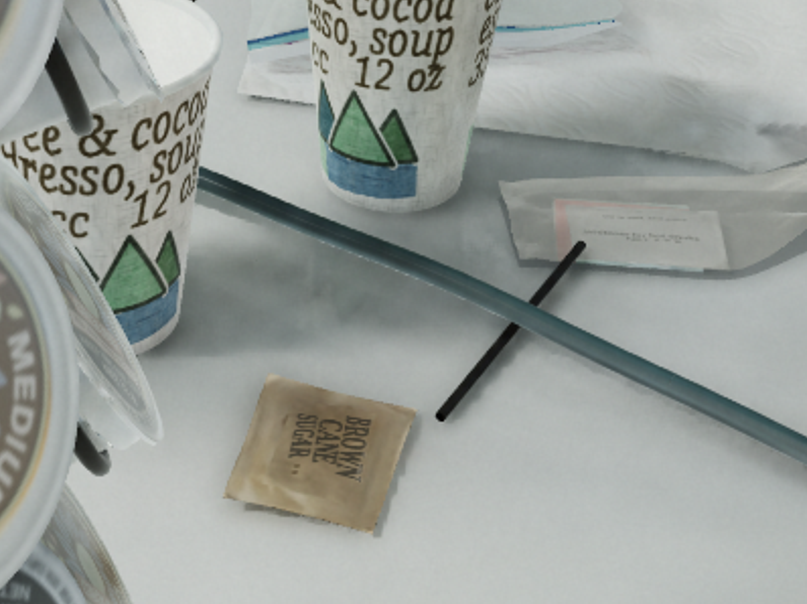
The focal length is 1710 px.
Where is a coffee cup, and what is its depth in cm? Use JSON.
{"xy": [402, 120], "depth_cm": 66.6}
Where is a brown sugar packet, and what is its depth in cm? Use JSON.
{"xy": [327, 467], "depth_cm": 55.4}
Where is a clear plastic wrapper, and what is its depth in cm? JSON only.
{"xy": [680, 236], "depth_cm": 67.9}
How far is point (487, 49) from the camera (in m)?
0.67
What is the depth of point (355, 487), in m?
0.55
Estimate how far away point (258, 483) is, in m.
0.55
